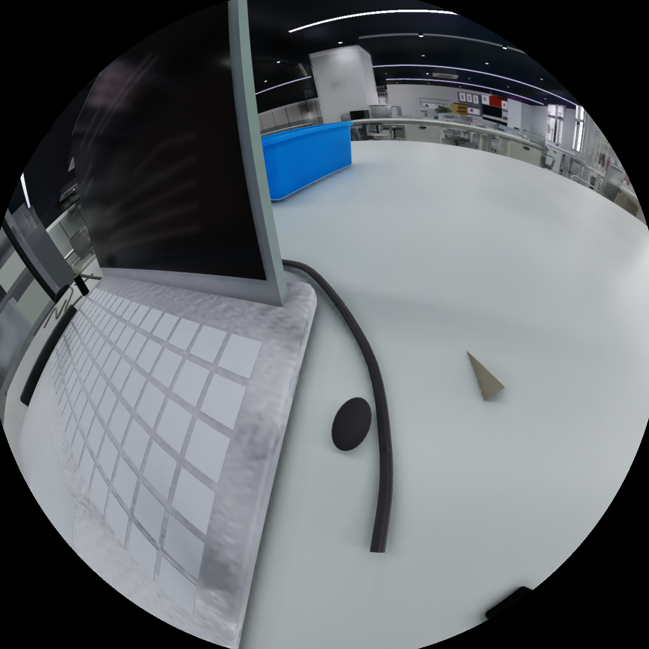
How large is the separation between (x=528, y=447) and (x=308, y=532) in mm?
94

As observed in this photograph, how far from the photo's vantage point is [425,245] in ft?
0.498

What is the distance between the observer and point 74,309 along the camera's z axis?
225 millimetres

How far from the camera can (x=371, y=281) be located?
136 millimetres

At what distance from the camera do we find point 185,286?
0.476ft

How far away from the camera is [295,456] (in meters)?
0.081

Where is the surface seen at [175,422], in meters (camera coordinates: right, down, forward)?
(-0.066, 0.043, 0.082)

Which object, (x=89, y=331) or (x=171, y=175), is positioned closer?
(x=171, y=175)

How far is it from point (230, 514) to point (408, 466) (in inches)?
2.62

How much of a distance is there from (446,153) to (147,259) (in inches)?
22.72

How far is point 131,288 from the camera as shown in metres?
0.178

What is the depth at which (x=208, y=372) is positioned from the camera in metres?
0.097

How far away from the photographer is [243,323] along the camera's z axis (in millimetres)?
113

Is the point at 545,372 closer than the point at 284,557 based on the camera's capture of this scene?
No

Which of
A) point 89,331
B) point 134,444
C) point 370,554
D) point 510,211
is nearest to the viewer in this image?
point 370,554

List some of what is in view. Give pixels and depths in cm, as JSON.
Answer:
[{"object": "small triangular wedge", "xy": [494, 383], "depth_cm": 7.6}, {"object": "blue plastic bin", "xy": [312, 144], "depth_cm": 24.2}]

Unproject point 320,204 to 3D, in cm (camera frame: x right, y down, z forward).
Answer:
(-0.5, -13.0, 22.9)

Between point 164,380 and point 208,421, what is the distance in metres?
0.040
